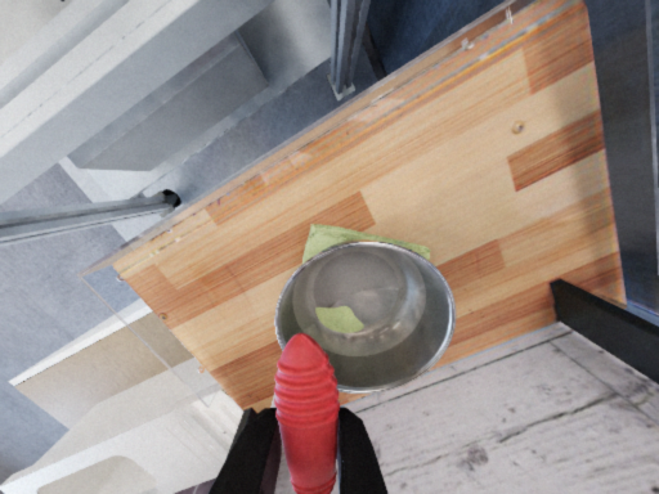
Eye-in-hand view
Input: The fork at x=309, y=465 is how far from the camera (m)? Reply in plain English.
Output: Estimated at 0.082 m.
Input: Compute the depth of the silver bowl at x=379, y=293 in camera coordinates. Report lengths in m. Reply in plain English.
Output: About 0.192 m from the camera.
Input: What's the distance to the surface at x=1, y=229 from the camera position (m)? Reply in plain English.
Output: Roughly 0.320 m.
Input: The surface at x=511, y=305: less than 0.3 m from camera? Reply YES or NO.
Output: YES
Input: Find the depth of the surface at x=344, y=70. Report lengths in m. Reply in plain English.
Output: Close to 0.443 m.
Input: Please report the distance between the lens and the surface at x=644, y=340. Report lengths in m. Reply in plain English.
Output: It's 0.139 m away.
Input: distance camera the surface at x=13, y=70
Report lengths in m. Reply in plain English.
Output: Roughly 0.152 m.
